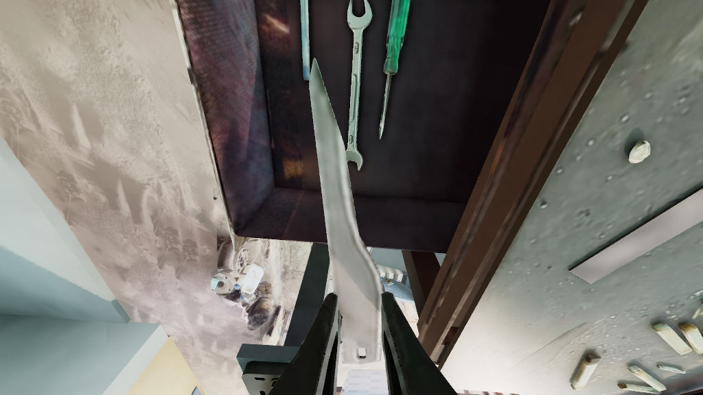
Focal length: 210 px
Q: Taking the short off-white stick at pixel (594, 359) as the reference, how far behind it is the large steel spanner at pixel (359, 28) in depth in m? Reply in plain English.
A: The large steel spanner at pixel (359, 28) sits 0.061 m further back.
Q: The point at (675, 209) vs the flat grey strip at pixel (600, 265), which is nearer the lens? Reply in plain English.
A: The closer one is the point at (675, 209).
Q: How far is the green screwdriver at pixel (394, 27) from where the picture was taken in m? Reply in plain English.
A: The camera is 0.230 m from the green screwdriver at pixel (394, 27).
